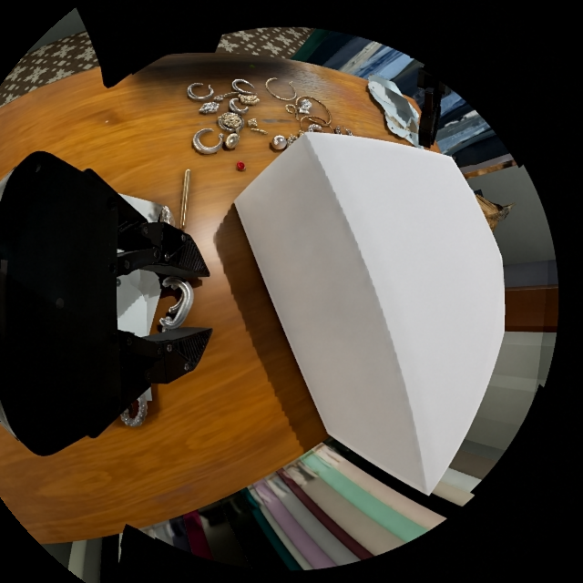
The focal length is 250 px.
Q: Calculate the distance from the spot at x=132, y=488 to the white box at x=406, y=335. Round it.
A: 29 cm.
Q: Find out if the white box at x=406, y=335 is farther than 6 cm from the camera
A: Yes.
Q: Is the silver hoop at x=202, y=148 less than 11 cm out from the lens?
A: No.
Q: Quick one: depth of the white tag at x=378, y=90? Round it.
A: 34 cm.
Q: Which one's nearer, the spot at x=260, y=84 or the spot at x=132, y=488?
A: The spot at x=132, y=488.
